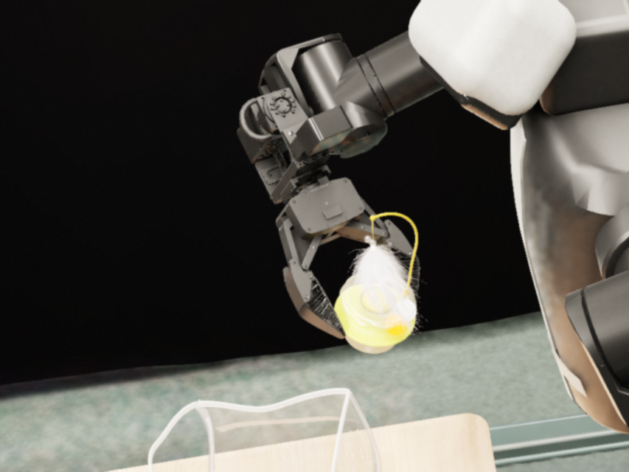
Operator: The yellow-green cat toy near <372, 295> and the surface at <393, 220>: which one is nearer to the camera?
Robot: The yellow-green cat toy near <372, 295>.
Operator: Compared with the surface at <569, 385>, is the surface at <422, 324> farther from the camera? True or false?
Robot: True.
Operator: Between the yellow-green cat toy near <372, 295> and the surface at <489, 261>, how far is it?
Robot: 133 centimeters.
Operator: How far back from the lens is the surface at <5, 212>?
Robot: 357 centimeters.
